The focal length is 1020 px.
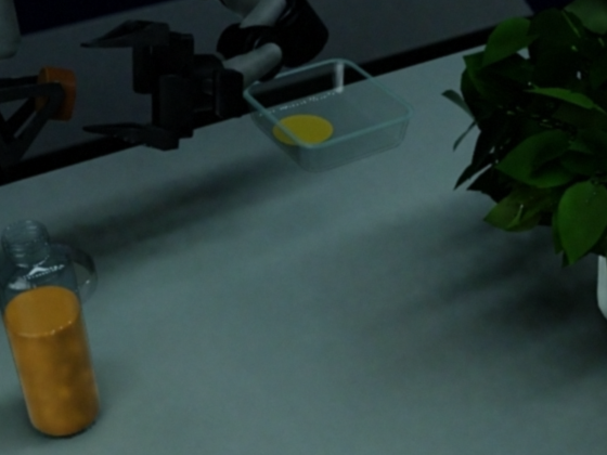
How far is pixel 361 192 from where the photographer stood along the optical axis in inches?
48.80

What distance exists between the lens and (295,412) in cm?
94.6

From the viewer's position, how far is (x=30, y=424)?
0.94m

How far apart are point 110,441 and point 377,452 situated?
243 millimetres

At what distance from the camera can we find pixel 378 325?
41.01 inches

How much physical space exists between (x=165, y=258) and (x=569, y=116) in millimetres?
475

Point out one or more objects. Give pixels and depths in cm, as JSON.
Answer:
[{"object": "green plant", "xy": [564, 152], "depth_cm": 85.0}, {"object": "clear glass container", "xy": [326, 99], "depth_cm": 142.0}, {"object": "wooden bottle cap", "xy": [69, 100], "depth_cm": 92.1}]

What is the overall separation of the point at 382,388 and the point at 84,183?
50.4 centimetres

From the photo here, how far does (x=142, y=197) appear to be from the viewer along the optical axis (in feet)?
4.07

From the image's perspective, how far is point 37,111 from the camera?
0.94 meters

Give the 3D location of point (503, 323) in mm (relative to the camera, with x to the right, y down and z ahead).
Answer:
(205, 99, 1041)

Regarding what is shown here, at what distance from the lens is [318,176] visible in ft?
4.17

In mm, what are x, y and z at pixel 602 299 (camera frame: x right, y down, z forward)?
(307, 74, 1044)

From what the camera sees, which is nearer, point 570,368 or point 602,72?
point 602,72

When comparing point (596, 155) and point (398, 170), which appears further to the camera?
point (398, 170)

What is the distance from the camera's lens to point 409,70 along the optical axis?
1.49 meters

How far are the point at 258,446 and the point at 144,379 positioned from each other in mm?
144

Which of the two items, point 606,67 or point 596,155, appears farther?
point 606,67
